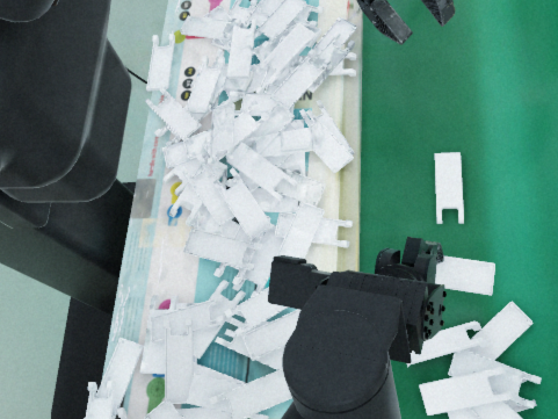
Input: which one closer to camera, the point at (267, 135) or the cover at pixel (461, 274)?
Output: The cover at pixel (461, 274).
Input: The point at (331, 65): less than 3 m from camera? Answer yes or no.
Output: Yes.
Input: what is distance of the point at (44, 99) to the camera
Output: 0.541 m.
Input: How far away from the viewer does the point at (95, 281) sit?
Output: 1.135 m.
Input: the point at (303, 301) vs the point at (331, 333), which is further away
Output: The point at (303, 301).
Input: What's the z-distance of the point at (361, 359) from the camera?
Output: 0.470 m.
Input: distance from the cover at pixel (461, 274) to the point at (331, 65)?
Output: 0.411 m.
